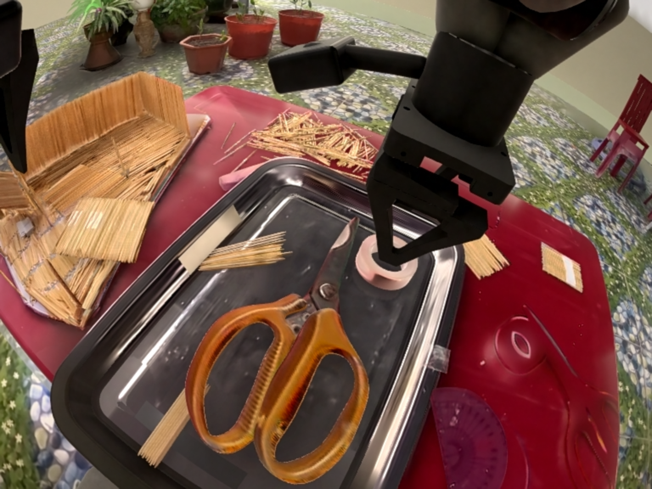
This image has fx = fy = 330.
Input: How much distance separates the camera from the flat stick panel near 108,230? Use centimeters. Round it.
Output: 23 centimetres
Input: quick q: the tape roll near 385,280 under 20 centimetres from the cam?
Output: no
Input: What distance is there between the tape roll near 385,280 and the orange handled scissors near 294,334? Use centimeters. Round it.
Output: 8 centimetres
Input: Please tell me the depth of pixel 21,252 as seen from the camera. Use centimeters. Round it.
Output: 21 centimetres
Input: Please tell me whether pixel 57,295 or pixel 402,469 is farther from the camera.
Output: pixel 57,295
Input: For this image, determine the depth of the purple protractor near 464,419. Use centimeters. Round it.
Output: 19 centimetres
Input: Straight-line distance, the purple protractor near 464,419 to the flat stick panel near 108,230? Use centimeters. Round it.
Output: 31 centimetres
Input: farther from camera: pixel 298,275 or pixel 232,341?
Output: pixel 298,275
